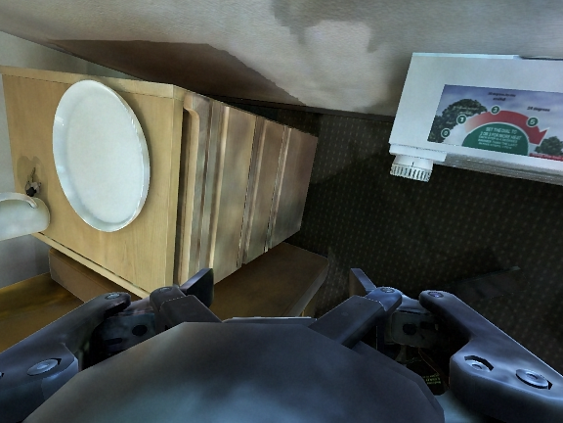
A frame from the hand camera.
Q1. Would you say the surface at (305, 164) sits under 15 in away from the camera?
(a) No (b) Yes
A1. a

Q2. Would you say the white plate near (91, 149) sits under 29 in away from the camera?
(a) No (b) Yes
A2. b

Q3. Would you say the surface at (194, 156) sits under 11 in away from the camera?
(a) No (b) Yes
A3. a

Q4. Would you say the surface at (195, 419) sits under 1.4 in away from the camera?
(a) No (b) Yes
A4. b

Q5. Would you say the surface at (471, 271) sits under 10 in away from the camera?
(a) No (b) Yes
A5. a

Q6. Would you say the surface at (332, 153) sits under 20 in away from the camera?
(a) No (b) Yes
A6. a

